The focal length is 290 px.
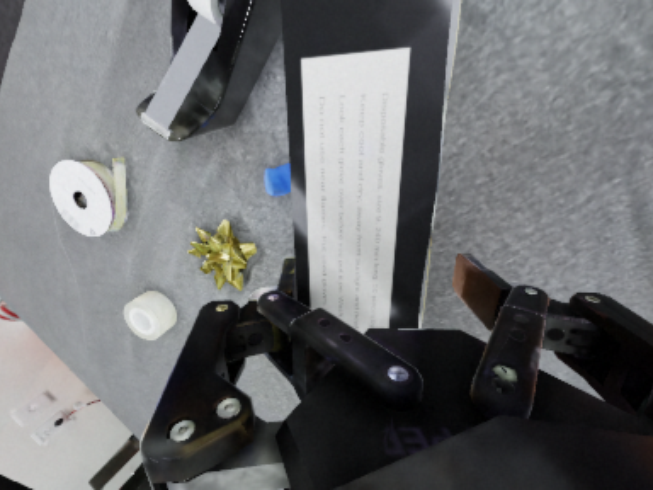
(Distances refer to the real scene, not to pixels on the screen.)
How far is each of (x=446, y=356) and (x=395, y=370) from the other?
0.92 inches

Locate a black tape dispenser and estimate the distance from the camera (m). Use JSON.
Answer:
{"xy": [218, 96], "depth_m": 0.203}

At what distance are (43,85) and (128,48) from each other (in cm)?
12.2

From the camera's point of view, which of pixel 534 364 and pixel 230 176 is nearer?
pixel 534 364

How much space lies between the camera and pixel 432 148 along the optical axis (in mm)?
100

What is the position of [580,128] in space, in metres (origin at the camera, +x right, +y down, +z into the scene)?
(0.162, -0.074, 0.192)

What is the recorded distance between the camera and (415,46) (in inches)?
3.59

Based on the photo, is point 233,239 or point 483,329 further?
point 233,239

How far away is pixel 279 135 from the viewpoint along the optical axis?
243mm

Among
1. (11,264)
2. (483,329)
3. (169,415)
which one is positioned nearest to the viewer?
(169,415)

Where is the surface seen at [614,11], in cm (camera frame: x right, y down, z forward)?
(16.2, -13.2, 17.0)

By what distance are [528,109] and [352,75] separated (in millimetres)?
160

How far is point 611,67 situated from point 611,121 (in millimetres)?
31

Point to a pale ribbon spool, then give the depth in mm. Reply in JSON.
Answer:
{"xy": [75, 196], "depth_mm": 305}

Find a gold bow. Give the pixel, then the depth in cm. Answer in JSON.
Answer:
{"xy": [230, 262], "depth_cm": 28.1}

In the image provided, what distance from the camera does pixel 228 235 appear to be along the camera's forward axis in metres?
0.28

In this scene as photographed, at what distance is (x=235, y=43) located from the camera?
18.0cm

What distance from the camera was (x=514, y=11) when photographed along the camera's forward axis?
180 millimetres

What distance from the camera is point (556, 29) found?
179 mm

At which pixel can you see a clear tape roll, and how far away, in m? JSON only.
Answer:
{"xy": [160, 313], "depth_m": 0.329}

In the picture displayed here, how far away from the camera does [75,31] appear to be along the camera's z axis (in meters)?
0.26
